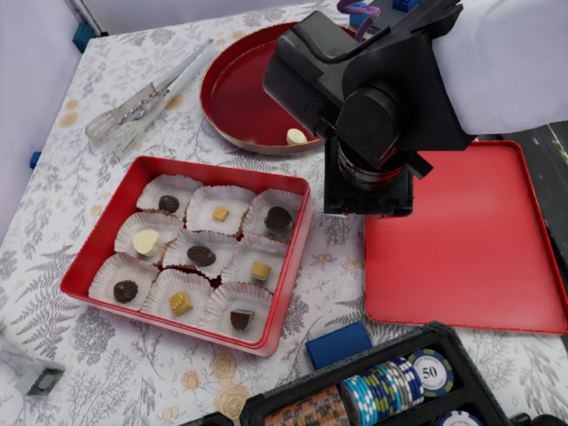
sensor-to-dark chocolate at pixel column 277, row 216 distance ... 44.0 centimetres.
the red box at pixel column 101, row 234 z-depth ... 43.4 centimetres.
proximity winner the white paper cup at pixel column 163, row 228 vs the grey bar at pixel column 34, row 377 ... The grey bar.
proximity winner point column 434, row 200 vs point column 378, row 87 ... Point column 378, row 87.
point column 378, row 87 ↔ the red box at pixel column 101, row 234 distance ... 39.6 centimetres.
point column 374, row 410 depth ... 28.1 centimetres.
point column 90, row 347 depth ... 41.2 centimetres.
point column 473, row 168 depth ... 45.5 centimetres.
